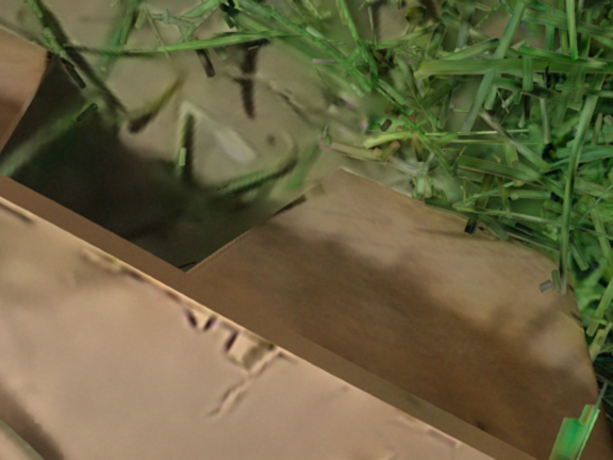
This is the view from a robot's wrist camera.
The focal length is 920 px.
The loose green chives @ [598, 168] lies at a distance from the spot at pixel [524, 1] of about 10.6 centimetres.
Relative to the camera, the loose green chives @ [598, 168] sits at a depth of 52.1 centimetres.
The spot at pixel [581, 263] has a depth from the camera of 50.7 centimetres.
